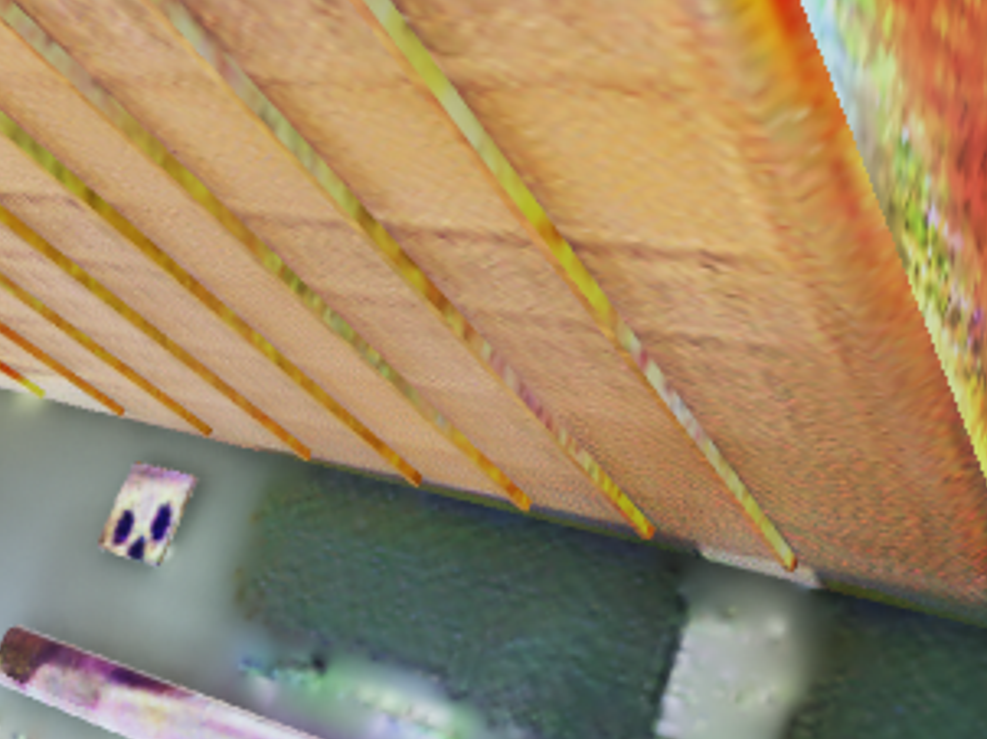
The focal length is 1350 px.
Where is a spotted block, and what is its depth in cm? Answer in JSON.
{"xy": [158, 515], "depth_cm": 56.4}
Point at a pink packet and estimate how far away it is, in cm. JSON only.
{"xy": [200, 730], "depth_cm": 49.5}
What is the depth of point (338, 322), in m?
0.37
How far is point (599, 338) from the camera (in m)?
0.31
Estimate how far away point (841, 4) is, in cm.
20.2
